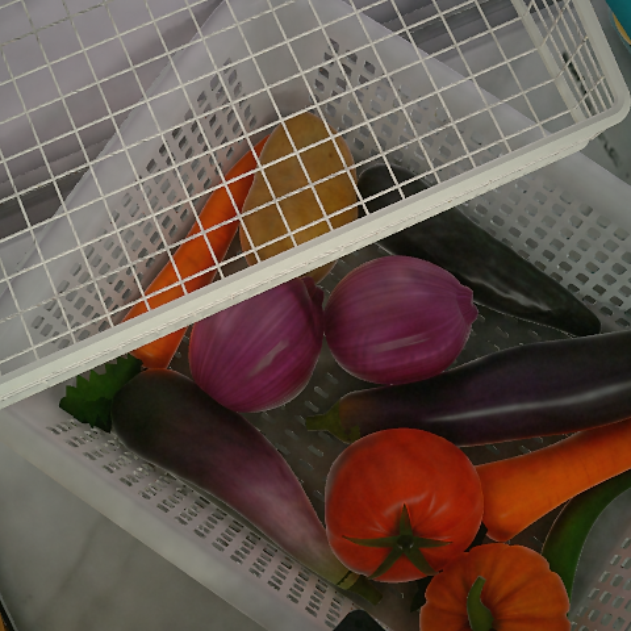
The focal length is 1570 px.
the red tomato at (414, 529) grasp width - 8 centimeters
object width the purple onion at (410, 312) - 7 centimeters
closer to camera (the white wire basket at (7, 383) vs the red tomato at (414, 529)) - the white wire basket
